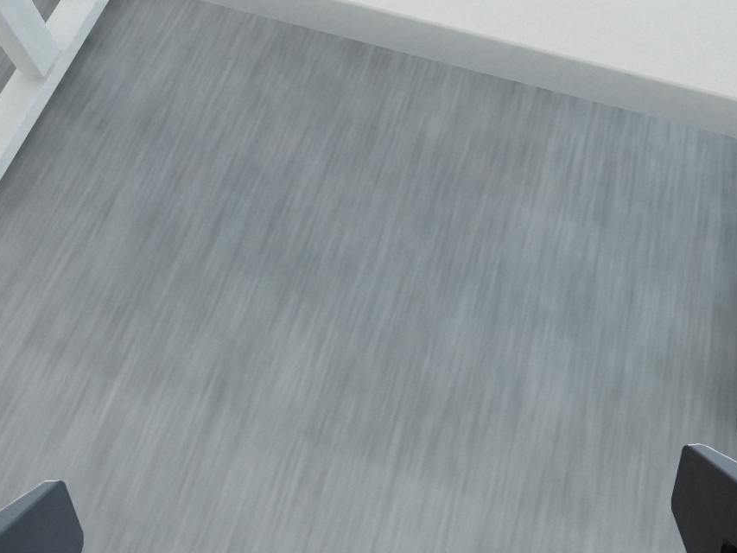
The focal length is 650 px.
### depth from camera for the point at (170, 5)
about 50.0 inches

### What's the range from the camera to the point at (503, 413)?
about 38.0 inches

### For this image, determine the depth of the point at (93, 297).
about 40.5 inches

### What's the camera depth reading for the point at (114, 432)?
about 37.2 inches

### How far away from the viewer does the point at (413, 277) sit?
about 41.3 inches

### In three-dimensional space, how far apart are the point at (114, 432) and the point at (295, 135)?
about 22.7 inches

